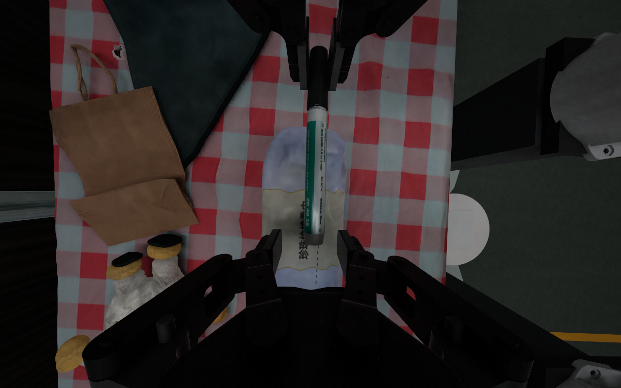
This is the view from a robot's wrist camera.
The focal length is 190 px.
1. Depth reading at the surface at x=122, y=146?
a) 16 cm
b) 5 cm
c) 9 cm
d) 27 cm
d
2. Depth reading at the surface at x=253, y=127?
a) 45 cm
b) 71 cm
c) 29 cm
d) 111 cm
c
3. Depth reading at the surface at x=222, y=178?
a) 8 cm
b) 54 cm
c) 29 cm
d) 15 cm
c
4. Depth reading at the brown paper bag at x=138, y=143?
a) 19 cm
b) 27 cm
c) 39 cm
b
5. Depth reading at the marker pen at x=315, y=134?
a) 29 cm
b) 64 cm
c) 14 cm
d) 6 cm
c
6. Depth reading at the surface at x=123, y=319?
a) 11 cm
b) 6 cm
b
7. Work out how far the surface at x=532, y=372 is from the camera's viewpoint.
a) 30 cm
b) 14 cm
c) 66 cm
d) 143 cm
a
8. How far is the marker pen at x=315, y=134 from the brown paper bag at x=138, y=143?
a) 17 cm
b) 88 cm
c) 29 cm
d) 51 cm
c
